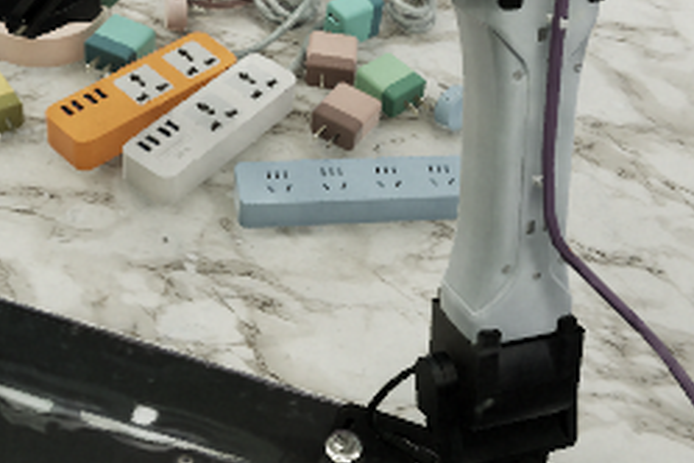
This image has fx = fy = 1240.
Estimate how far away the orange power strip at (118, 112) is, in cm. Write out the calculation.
Real size ≈ 16.4 cm
Edges: (50, 147), (233, 55)
Size in the image = √((233 − 50)² + (147 − 55)²) = 205 px
Depth = focal length × real size / size in the image = 1240 × 16.4 / 205 = 99.2 cm
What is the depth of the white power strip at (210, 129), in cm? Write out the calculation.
Real size ≈ 5.7 cm
Edges: (186, 99), (233, 158)
Size in the image = √((233 − 186)² + (158 − 99)²) = 75 px
Depth = focal length × real size / size in the image = 1240 × 5.7 / 75 = 94.2 cm
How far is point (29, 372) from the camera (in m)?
0.809
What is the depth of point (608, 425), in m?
0.860
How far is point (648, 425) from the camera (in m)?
0.865
